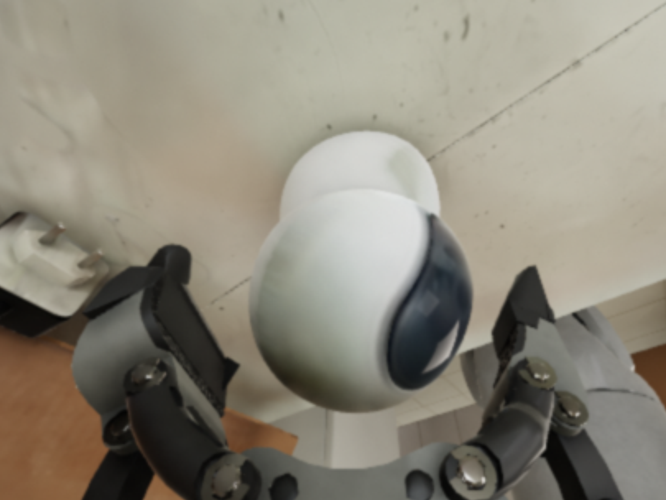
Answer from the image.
> Find the distance between pixel (411, 191) and the camera. (in centimeters)
The z-distance from the camera to pixel (411, 191) is 12.4 cm.
> Relative to the camera, is pixel (582, 311) farther off than pixel (541, 331)?
yes
> Give the depth of pixel (10, 482) relative to the camera. (in centimeters)
The distance from the camera to pixel (10, 482) is 20.0 cm.
> How far from the camera would you say pixel (290, 314) is (centimeters)?
Along the camera's viewing axis, pixel (290, 314) is 8.5 cm out.
> Check whether pixel (430, 459) lies at a greater depth than pixel (339, 403).
no
> How far is pixel (339, 403) from pixel (430, 459) (centimeters)?
The Euclidean distance from pixel (339, 403) to pixel (430, 459) measures 3.6 cm.
> Any idea how far pixel (541, 331) is from pixel (411, 191) (centimeters)?
As the crow flies, pixel (541, 331) to pixel (411, 191) is 6.7 cm.
> Now find how far pixel (10, 482) is from pixel (290, 314). (in centimeters)
The estimated distance from pixel (10, 482) to pixel (290, 314) is 24.4 cm.
